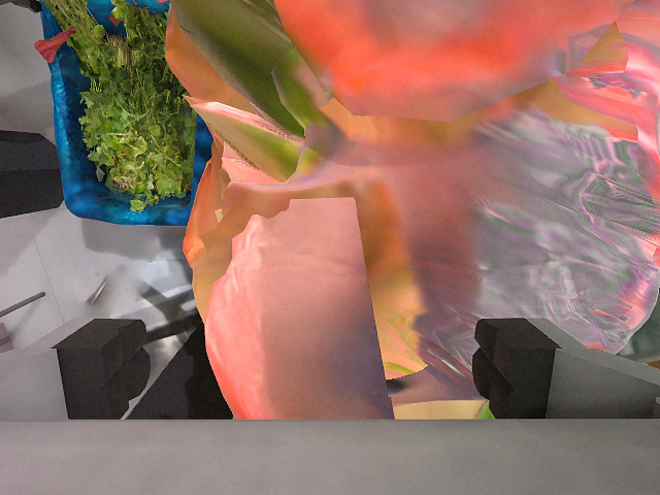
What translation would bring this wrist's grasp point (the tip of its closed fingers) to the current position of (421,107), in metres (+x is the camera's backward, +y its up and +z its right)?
(-0.036, 0.070, 0.035)

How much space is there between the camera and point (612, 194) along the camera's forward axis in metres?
0.16

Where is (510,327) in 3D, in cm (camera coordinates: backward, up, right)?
(-8.1, -1.7, 3.8)

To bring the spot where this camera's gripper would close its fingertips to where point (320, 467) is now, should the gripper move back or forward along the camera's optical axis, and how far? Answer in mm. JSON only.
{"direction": "back", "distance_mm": 60}

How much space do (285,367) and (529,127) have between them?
0.430 feet

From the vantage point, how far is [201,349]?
74.2 centimetres

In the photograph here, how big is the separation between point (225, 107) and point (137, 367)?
113mm

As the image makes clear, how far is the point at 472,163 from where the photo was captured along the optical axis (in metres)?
0.15

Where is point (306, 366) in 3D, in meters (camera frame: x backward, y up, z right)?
(-0.130, -0.041, -0.008)

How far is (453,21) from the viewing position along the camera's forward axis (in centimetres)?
12.2

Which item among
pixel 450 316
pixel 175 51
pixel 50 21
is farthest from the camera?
pixel 50 21

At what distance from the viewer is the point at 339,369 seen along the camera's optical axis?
0.13 meters

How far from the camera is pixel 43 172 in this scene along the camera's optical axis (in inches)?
35.04

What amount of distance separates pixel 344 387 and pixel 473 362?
56 mm

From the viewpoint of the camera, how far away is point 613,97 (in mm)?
146

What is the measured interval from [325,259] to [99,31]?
0.88 meters

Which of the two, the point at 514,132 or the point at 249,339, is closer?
the point at 249,339

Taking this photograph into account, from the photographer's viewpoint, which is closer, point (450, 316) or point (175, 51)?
point (450, 316)

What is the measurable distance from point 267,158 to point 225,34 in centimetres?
4.7

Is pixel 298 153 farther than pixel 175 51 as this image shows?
No

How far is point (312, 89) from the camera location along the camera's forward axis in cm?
15.2

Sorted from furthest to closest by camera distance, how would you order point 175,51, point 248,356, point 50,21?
point 50,21 → point 175,51 → point 248,356

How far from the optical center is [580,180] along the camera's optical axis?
0.497 feet

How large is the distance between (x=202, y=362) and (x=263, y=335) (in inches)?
25.61

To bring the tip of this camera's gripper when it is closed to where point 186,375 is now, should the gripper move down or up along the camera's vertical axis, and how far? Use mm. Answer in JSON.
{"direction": "down", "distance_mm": 196}

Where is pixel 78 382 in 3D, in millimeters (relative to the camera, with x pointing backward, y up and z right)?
(-74, -26, -49)

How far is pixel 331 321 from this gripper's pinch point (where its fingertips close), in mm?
46
